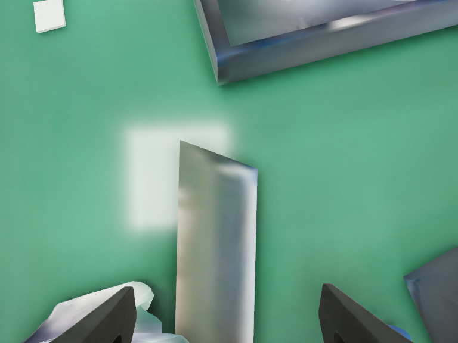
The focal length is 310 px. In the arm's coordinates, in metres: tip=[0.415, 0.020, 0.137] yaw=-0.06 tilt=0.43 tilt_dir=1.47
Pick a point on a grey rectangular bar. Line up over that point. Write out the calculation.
Grey rectangular bar: pixel (204, 278)
Where the gripper would land: (225, 268)
Offset right in the picture ≈ -0.009 m
Offset up in the picture ≈ -0.005 m
Picture right, in the arm's axes = (cos(yaw), sin(yaw)) = (cos(-0.06), sin(-0.06)) = (0.998, -0.060)
Picture up, in the arm's axes = (-sin(yaw), cos(yaw)) = (0.060, 0.998)
Move = offset right * picture right + offset up * picture up = -0.009 * (0.998, -0.060) + (-0.005) * (0.060, 0.998) = (-0.009, -0.004) m
New position = tip + move = (0.415, 0.020) + (-0.009, -0.004) = (0.406, 0.016) m
Distance to move = sqrt((-0.009)^2 + (-0.004)^2) = 0.010 m
Lined up already (within 0.02 m)? 0.010 < 0.02, so yes
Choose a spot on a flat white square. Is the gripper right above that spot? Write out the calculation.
Flat white square: pixel (45, 14)
Where the gripper would land: (225, 268)
Offset right in the picture ≈ -0.097 m
Offset up in the picture ≈ 0.129 m
Picture right, in the arm's axes = (cos(yaw), sin(yaw)) = (cos(-0.06), sin(-0.06)) = (0.998, -0.060)
Picture up, in the arm's axes = (-sin(yaw), cos(yaw)) = (0.060, 0.998)
Move = offset right * picture right + offset up * picture up = -0.097 * (0.998, -0.060) + 0.129 * (0.060, 0.998) = (-0.089, 0.135) m
New position = tip + move = (0.415, 0.020) + (-0.089, 0.135) = (0.326, 0.155) m
Distance to move = sqrt((-0.089)^2 + 0.135^2) = 0.162 m
Lined up (within 0.02 m)? 0.162 >= 0.02, so no
